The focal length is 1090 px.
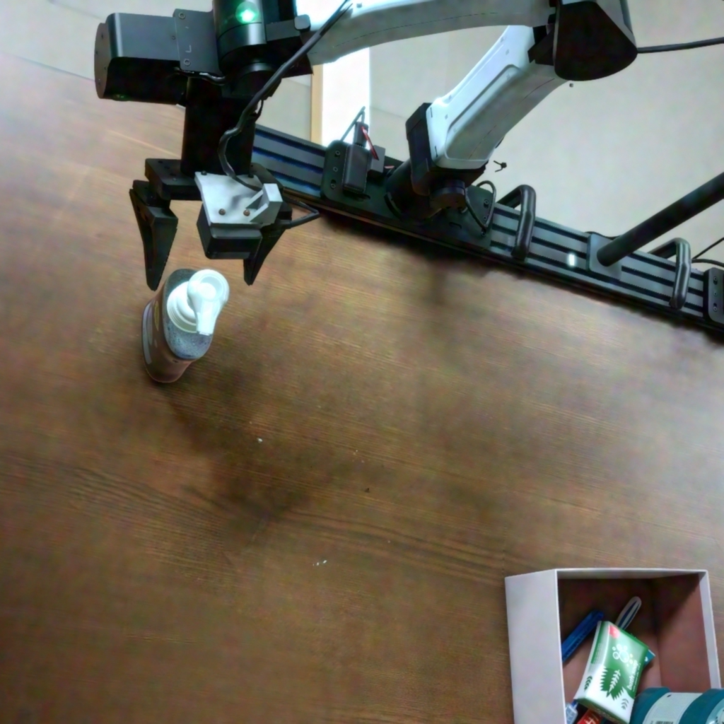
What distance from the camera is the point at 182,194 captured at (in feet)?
2.845

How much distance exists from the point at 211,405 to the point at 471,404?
288 millimetres

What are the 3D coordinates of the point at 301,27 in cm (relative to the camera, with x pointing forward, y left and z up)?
(76.1, 4.2, 23.2)

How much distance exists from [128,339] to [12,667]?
30.9 centimetres

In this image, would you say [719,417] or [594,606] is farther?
[719,417]

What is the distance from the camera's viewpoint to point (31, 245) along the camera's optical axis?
1018 millimetres

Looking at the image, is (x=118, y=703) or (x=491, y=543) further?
(x=491, y=543)

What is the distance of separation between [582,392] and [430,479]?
0.226m

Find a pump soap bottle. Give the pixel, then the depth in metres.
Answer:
(177, 353), 0.948 metres

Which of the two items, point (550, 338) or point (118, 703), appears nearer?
point (118, 703)

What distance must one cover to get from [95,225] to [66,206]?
0.105 ft

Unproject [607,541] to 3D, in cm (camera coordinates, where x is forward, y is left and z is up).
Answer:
(120.0, -26.9, -19.7)

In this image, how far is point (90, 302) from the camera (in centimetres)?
102.7

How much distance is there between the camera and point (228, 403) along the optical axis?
105.9 centimetres

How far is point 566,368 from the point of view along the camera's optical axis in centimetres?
123.6

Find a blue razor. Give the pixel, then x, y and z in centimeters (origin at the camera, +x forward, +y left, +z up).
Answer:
(592, 623), at (114.9, -24.2, -27.4)

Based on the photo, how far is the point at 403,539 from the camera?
43.26 inches

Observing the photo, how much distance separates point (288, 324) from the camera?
1.106 metres

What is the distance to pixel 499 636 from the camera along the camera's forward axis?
1116 mm
